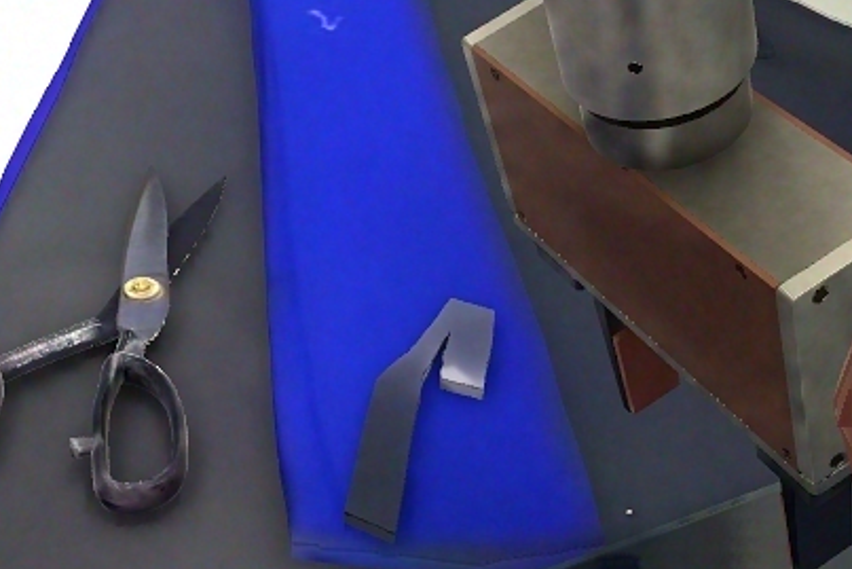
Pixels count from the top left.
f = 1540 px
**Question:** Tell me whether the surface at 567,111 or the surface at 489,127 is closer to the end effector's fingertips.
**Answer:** The surface at 567,111

